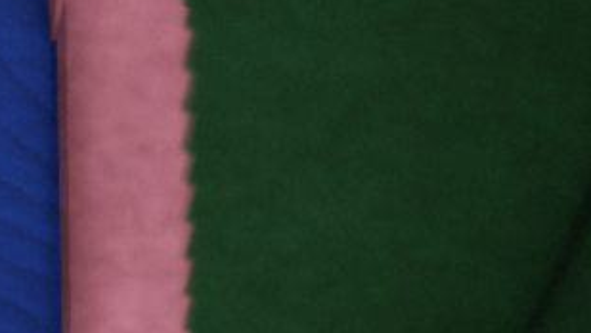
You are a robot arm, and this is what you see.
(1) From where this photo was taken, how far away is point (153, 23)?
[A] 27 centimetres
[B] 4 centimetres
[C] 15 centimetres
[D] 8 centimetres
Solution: C
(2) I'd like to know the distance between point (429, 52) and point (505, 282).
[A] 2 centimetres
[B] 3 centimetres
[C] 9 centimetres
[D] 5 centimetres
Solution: B
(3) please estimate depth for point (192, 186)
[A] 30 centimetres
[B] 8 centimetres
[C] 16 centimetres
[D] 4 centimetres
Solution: C
